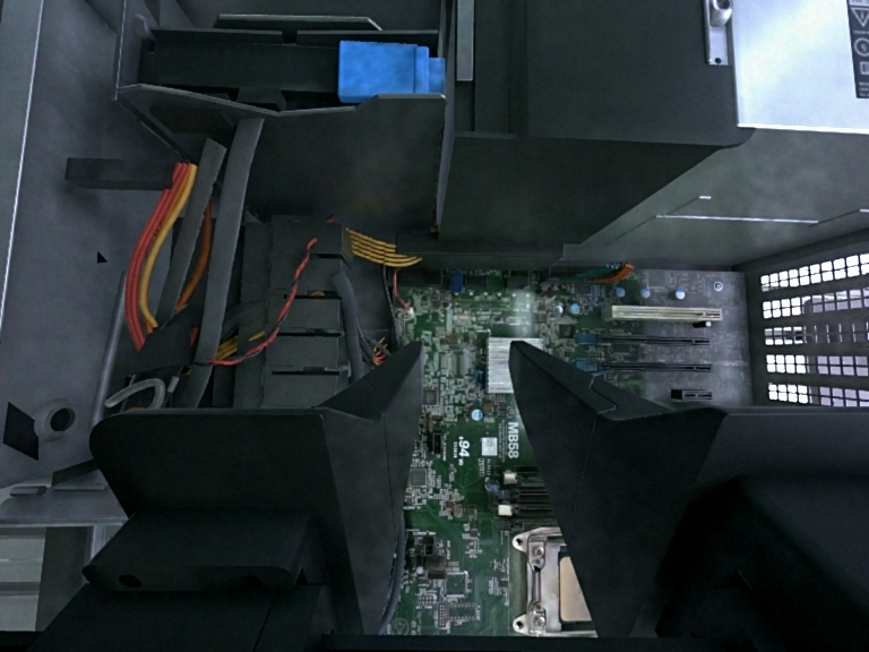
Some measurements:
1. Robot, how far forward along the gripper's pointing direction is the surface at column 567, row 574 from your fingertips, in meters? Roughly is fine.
Approximately 0.04 m
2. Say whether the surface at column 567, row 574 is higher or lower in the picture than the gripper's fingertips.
Lower
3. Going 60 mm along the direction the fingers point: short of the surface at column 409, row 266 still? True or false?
True
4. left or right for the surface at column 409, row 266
Left
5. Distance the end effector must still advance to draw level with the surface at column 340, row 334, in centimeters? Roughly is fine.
Approximately 6 cm
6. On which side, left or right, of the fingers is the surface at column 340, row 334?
Left
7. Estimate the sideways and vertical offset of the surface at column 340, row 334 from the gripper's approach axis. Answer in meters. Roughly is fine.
Left by 0.06 m, down by 0.02 m
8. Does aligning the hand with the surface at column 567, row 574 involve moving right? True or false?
True
